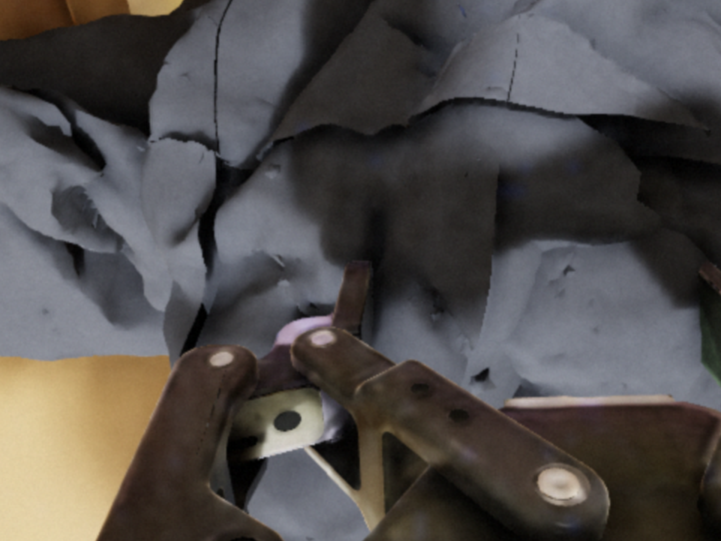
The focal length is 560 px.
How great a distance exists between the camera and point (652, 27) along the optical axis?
0.155m

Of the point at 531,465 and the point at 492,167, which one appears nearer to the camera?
the point at 531,465

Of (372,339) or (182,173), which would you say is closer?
(372,339)

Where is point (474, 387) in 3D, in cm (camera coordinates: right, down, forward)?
(3.2, 3.2, 15.1)

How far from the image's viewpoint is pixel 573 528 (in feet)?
0.216

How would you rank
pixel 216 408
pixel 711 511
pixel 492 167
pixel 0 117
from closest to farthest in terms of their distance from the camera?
pixel 711 511, pixel 216 408, pixel 492 167, pixel 0 117

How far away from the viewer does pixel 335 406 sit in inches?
4.60

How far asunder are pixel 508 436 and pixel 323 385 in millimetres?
39

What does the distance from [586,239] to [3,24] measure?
0.241 meters

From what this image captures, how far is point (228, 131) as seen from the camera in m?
0.194

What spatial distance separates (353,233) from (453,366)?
4.8cm

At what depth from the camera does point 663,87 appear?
14.7 cm

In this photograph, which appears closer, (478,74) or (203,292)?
(478,74)

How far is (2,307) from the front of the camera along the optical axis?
0.844 ft

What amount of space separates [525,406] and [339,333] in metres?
0.040

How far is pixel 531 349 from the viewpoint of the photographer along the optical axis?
147 millimetres

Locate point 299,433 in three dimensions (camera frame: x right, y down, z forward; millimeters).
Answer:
(-11, 32, 116)

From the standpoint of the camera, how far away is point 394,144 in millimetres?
160

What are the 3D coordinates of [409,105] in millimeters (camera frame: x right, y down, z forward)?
(15, -48, 159)

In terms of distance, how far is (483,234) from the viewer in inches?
5.32

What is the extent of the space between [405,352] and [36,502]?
0.218m

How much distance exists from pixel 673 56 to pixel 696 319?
0.077 metres

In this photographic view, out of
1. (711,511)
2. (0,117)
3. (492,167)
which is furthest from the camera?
(0,117)
